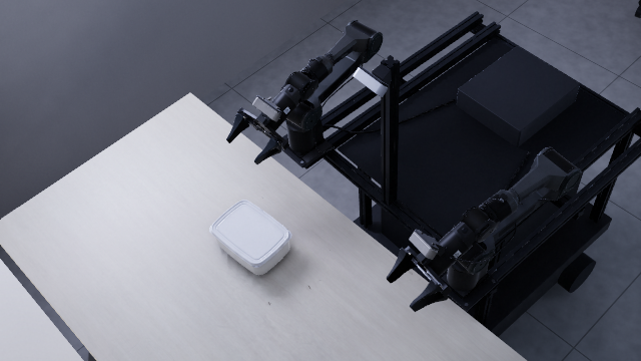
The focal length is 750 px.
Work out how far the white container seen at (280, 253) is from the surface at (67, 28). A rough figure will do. 1.3 m
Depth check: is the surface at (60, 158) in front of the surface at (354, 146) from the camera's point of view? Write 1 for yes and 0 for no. 0
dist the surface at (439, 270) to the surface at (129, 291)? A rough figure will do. 0.8 m
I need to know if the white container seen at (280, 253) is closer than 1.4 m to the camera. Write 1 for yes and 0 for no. 0
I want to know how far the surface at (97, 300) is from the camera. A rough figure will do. 1.9 m
